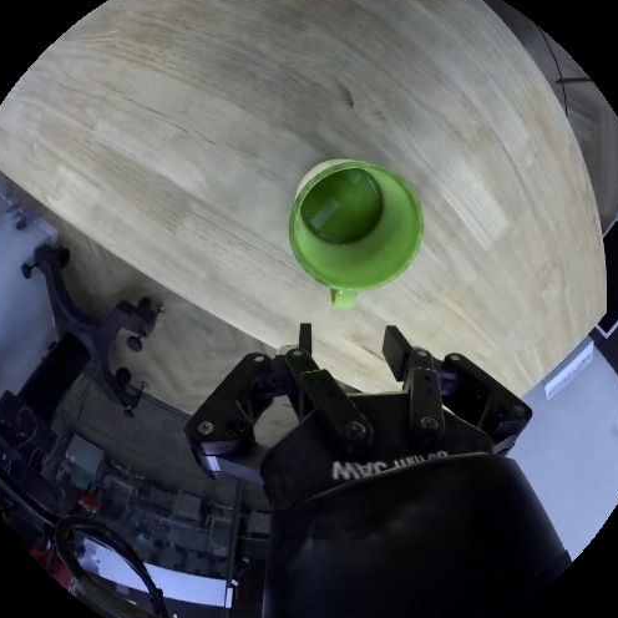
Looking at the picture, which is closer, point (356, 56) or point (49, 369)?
point (356, 56)

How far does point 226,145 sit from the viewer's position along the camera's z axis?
0.620 ft

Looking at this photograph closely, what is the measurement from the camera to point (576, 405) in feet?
2.439

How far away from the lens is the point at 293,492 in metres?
0.056

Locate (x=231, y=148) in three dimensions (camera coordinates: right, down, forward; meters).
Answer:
(-0.070, -0.146, 0.192)

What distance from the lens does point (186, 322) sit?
117.3 centimetres

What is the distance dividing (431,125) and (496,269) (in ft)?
0.640

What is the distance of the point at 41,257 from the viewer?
0.704 meters

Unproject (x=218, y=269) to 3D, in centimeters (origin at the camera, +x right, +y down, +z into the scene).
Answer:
(-9.9, -4.3, 26.3)

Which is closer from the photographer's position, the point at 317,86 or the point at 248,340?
the point at 317,86

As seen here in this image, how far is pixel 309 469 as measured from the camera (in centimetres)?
6.3

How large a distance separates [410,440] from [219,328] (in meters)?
1.220

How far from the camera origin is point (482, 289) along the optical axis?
0.279 meters

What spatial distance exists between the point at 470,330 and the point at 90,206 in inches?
20.98

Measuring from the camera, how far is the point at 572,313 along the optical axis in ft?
1.000

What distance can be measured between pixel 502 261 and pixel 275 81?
32.2 centimetres

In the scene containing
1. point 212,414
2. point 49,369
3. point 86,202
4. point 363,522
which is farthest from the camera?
point 49,369
